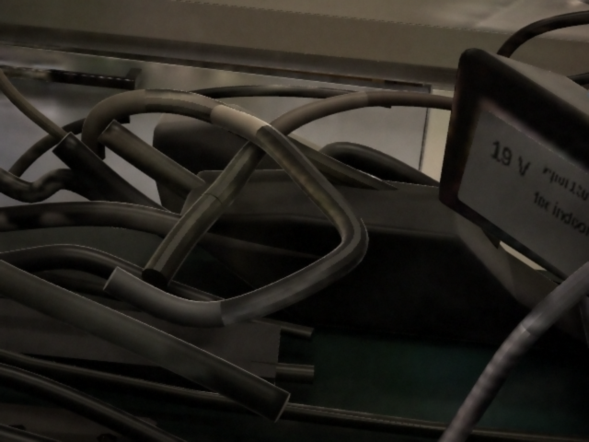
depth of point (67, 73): 103.9 centimeters
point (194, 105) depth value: 44.4 centimeters
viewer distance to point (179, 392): 37.0 centimeters
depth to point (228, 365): 33.4 centimeters
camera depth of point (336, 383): 40.2 centimeters
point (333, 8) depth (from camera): 104.3 centimeters
